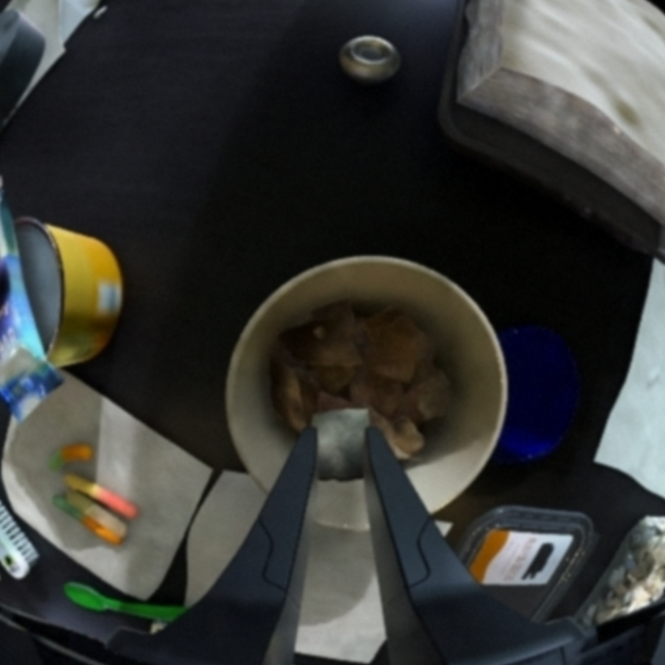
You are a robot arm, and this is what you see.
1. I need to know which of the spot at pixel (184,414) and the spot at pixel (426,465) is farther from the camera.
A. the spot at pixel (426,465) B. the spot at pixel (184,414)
B
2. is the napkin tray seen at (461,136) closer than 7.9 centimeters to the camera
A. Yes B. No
B
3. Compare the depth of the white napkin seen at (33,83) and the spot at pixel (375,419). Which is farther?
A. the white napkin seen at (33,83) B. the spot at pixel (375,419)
A
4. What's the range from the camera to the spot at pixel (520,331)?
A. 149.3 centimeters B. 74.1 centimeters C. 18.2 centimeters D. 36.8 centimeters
C
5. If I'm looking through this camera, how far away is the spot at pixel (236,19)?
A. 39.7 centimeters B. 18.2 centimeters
B
